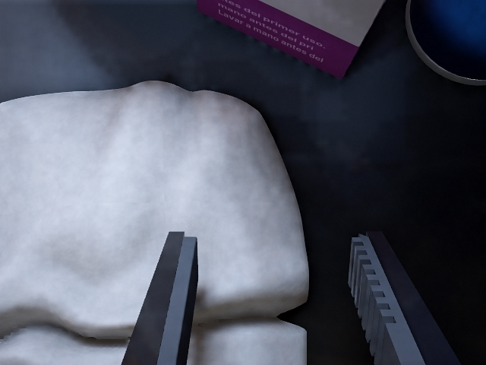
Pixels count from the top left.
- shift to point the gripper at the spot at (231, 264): 0.4 inches left; 0.4 inches down.
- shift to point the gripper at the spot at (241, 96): 0.3 inches left; 1.0 inches up.
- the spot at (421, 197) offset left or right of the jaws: 1.8 inches right.
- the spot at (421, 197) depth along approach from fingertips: 1.6 inches.
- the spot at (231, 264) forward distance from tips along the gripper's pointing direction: 0.5 inches.
